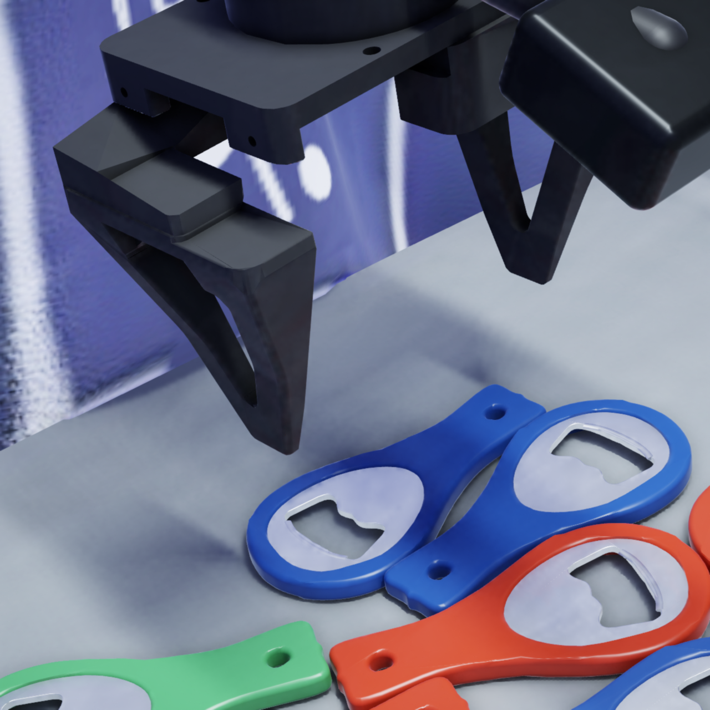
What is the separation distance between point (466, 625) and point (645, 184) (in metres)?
0.14

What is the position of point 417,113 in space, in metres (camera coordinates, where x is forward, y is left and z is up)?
(0.431, -0.014, 0.055)

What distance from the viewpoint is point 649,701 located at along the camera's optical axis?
432 mm

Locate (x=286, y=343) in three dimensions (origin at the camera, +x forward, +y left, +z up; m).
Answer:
(0.422, 0.015, 0.003)

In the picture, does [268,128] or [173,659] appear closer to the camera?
[268,128]

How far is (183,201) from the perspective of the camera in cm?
40.9

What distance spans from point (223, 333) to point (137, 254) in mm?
29

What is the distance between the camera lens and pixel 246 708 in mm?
454

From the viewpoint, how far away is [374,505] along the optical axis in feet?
1.66

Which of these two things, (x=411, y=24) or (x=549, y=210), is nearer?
(x=411, y=24)

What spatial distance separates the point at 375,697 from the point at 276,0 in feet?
0.53

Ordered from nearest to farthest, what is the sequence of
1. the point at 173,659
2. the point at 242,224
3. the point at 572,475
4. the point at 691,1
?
the point at 691,1 < the point at 242,224 < the point at 173,659 < the point at 572,475

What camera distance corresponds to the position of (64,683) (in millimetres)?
467

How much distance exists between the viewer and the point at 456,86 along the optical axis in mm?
420

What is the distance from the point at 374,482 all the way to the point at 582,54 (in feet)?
0.60

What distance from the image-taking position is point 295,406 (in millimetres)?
445

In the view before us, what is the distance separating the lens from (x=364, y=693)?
1.468 ft
